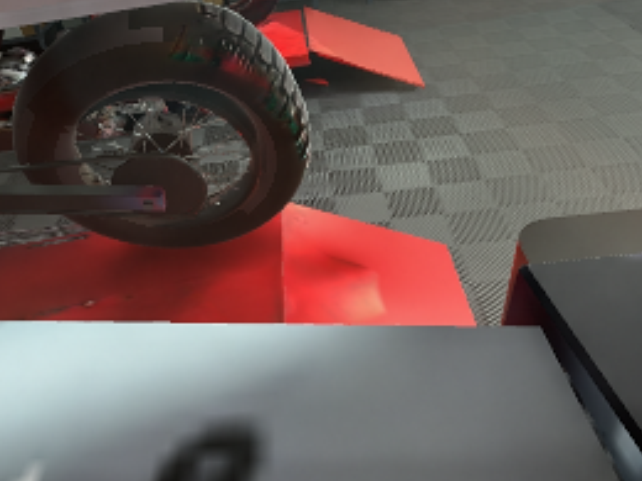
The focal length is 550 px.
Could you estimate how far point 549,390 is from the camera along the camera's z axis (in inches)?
2.82

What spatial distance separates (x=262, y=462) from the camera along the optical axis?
0.065 metres

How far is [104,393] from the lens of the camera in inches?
2.94

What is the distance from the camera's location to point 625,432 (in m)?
0.063

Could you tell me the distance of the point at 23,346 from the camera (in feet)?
0.273

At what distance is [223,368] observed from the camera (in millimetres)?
77

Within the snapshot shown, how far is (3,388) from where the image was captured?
76 mm

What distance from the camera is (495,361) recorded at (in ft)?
0.249

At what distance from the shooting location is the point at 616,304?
78 millimetres
